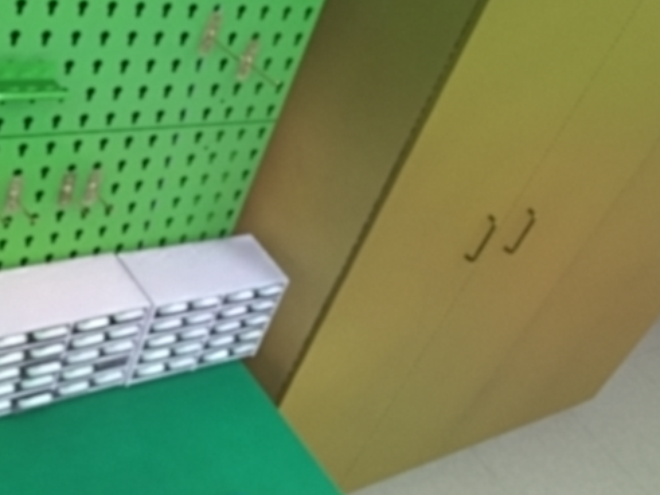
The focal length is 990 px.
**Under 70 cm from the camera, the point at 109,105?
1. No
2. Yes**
1

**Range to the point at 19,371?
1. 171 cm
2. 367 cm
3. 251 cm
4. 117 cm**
1

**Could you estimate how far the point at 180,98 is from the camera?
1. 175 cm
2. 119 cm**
1

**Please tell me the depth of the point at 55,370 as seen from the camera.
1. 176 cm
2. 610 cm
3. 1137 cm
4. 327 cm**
1

